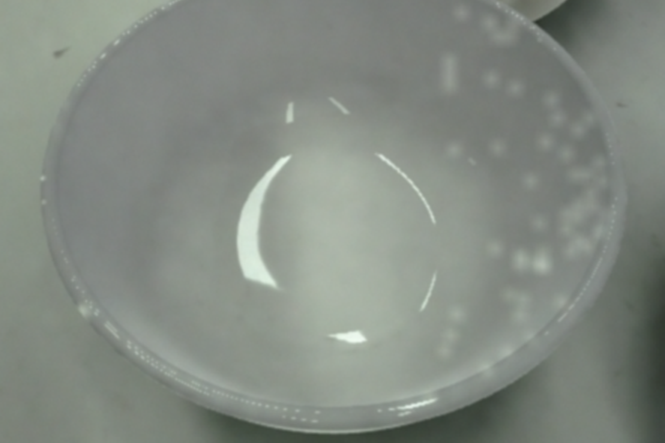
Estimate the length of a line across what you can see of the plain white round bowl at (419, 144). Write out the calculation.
Actual size ≈ 10.6 cm
Edge pixels: (40, 195), (627, 195)
Size in the image = 627 - 40 = 587 px
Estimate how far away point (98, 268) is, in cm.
10.9
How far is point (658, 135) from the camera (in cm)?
17.6
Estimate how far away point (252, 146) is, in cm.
16.3
